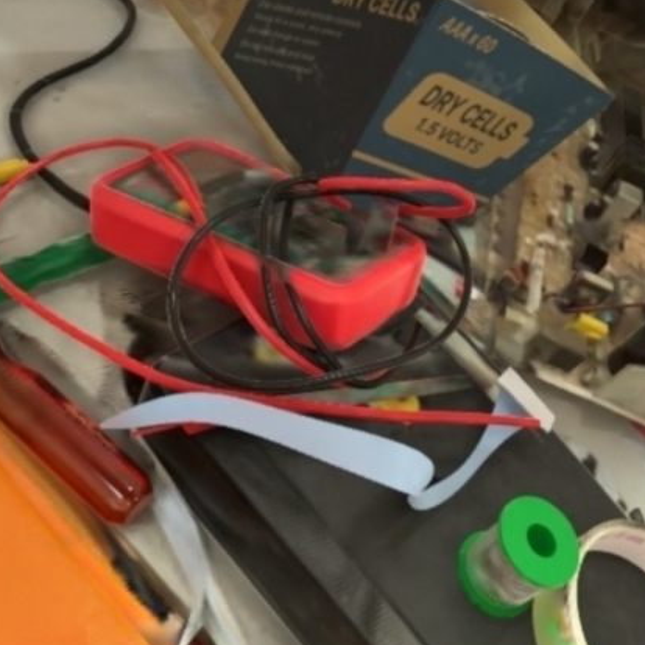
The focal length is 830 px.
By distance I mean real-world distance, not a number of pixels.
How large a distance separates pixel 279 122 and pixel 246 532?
270 millimetres

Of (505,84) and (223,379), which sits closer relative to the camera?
(223,379)

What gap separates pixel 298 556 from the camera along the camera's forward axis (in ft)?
0.864

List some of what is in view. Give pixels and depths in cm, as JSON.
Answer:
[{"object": "pale blue flat ribbon", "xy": [401, 468], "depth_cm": 22.9}, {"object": "red multimeter", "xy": [337, 298], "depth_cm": 29.8}]

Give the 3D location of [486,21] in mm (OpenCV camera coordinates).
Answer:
(78, -141, 367)

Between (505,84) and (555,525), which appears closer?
(555,525)

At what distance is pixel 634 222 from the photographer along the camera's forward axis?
50.0cm

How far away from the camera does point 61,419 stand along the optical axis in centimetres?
28.4

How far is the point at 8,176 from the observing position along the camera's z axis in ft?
1.240

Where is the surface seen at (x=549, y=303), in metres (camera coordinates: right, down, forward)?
(0.125, -0.014, 0.449)

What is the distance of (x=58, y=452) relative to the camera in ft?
0.920

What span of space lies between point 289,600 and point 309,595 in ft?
0.043

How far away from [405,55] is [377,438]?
0.712ft

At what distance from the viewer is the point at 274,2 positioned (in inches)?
18.08

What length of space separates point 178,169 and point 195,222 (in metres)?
0.048

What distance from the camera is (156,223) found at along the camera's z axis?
322 millimetres

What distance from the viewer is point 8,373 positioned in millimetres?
291
